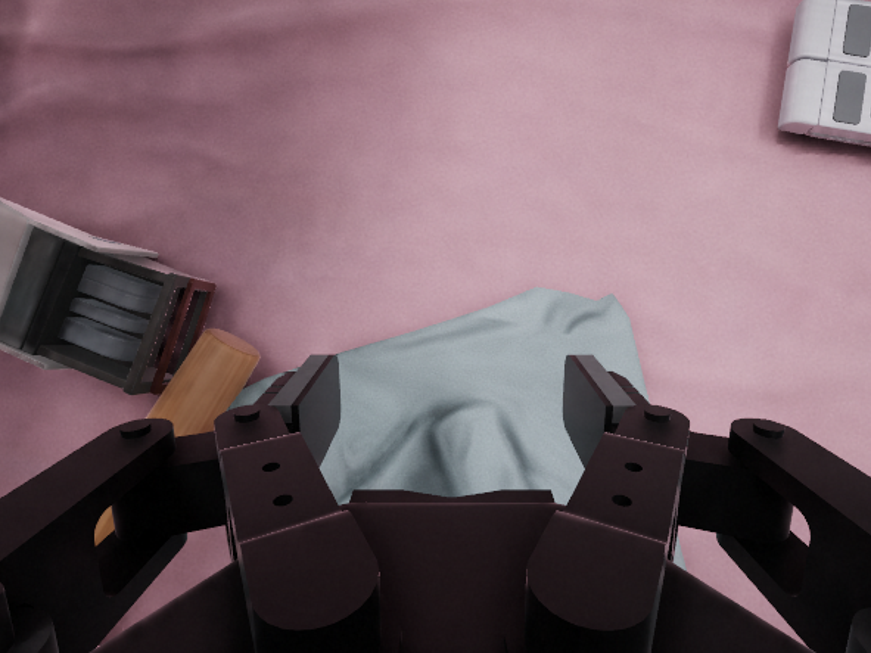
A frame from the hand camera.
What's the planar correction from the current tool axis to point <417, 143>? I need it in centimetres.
Left by 1.6cm, up by 7.6cm
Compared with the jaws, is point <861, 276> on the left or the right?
Right
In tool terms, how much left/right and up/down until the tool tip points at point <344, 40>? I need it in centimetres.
Left by 5.3cm, up by 12.7cm
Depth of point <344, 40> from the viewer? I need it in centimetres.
Approx. 25.3cm
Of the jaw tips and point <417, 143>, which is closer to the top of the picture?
Point <417, 143>
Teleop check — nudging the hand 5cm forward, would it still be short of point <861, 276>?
Yes
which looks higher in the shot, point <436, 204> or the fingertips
Point <436, 204>
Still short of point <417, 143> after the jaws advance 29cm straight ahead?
No
